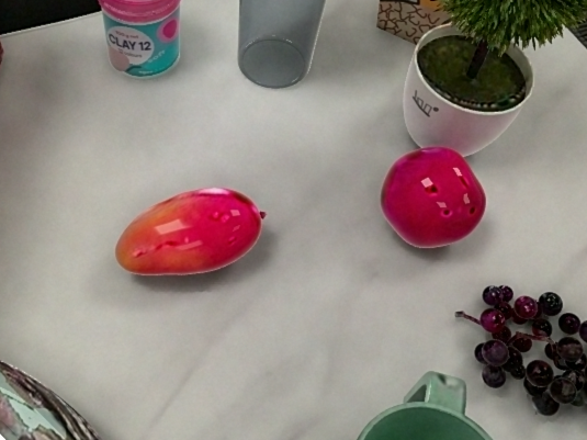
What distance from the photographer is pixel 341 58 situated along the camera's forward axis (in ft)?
2.224

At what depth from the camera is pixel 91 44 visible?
0.648 meters

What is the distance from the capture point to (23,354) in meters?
0.486

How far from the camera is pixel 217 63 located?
2.150ft

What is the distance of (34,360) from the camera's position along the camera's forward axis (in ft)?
1.591

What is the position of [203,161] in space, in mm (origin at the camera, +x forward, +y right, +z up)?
(594, -78, 50)

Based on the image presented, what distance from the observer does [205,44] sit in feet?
2.185

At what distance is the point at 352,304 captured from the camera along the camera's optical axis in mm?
542

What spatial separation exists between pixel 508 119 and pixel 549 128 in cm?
11.8

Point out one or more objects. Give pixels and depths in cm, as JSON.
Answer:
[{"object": "dark purple grapes", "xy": [565, 388], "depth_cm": 48.7}]

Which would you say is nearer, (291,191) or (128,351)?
(128,351)

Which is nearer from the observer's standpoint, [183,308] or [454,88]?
[183,308]

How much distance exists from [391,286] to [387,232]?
5.0 cm

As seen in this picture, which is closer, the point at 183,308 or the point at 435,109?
the point at 183,308

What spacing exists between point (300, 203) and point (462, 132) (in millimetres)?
141

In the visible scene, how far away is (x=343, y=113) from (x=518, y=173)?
16.1 cm

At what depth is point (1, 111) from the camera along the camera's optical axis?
0.594 m

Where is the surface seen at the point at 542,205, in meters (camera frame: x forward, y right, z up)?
(0.615, 0.211, 0.012)
